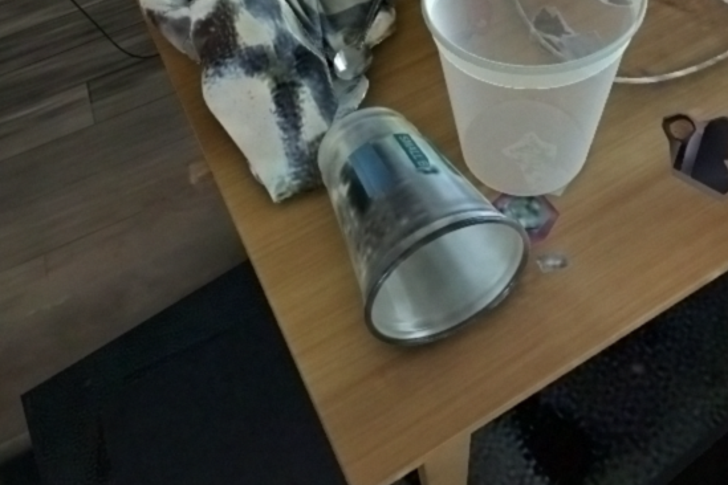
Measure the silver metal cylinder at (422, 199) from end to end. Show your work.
Actual size ≈ 13.5 cm
Edge pixels: (396, 111), (461, 329)
Size in pixels = √((461 − 396)² + (329 − 111)²) = 227 px
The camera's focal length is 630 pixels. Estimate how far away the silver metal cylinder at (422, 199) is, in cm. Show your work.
Distance = focal length × actual size / size in pixels = 630 × 13.5 / 227 = 37.5 cm
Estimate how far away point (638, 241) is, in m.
0.388
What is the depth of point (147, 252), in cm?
151.6
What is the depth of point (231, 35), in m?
0.465
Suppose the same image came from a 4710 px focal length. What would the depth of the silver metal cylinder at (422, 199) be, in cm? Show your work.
Distance = focal length × actual size / size in pixels = 4710 × 13.5 / 227 = 280.1 cm
